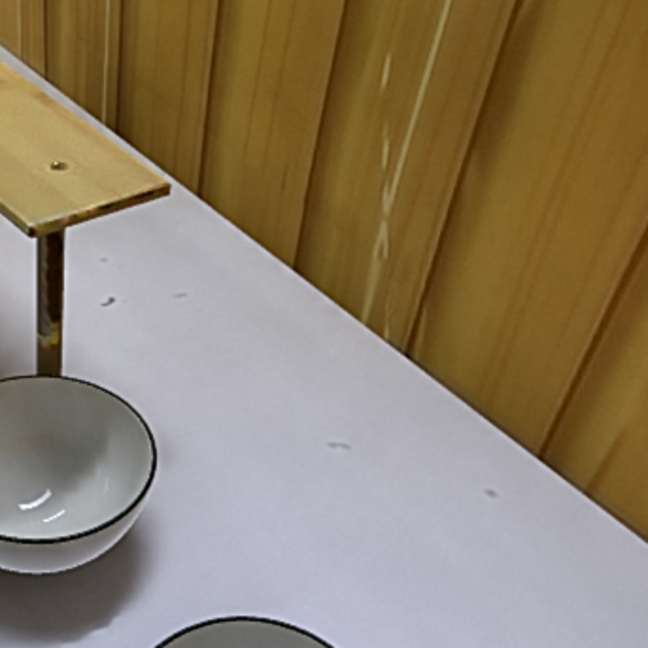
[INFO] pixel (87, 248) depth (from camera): 0.720m
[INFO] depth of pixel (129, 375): 0.622m
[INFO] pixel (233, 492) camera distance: 0.562m
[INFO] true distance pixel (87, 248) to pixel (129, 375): 0.141m
